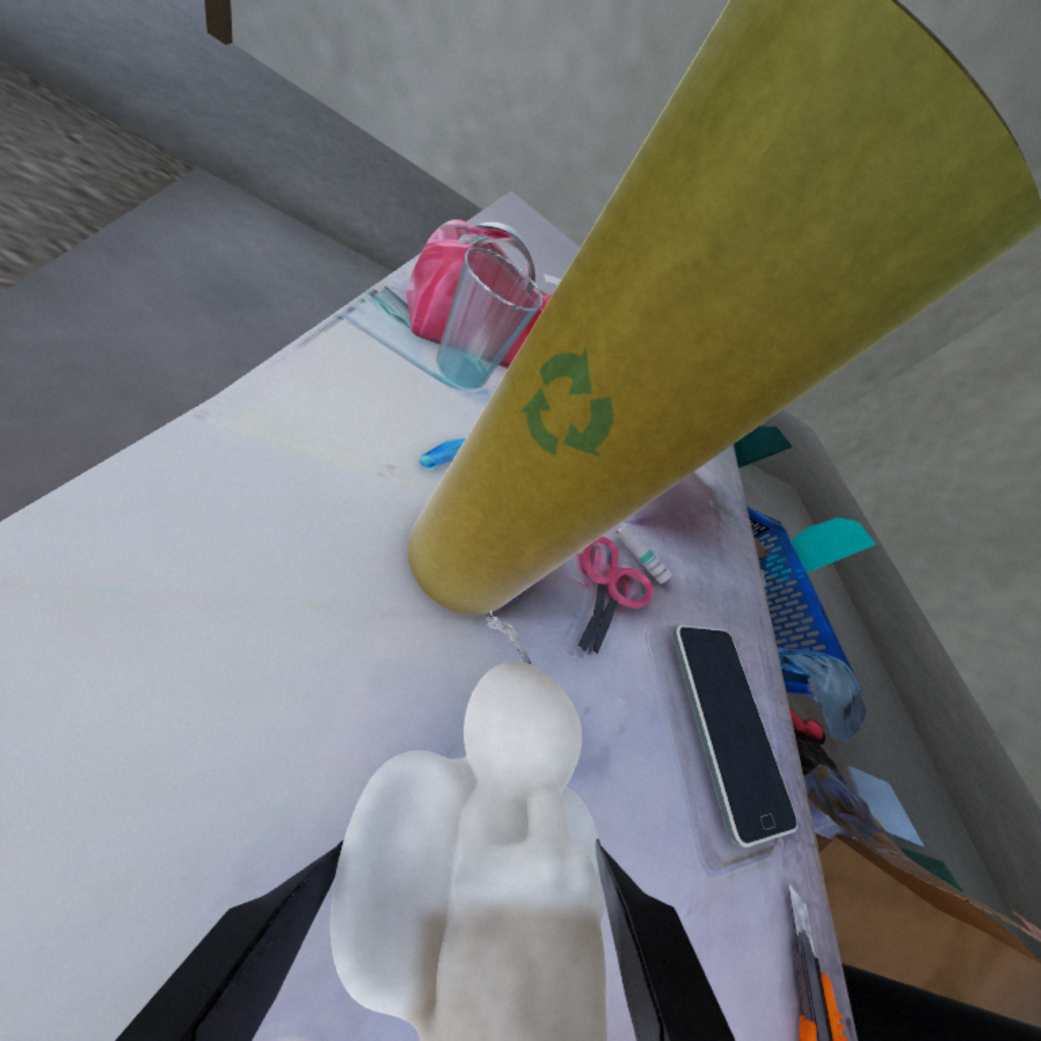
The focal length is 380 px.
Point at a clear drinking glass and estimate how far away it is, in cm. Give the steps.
Pixel: (473, 335)
Edges: (450, 311), (521, 332)
Apparent span = √((521 − 450)² + (332 − 311)²) = 74 px
Actual span ≈ 6.4 cm
Depth = focal length × actual span / apparent span = 380 × 6.4 / 74 = 32.9 cm
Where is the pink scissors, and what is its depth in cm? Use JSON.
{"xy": [609, 611], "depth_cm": 32.2}
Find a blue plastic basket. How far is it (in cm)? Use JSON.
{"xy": [789, 553], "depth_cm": 88.0}
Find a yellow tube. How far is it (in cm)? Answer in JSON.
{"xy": [853, 178], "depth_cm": 7.4}
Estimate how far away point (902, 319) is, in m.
0.096
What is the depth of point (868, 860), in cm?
83.1
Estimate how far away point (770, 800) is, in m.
0.299
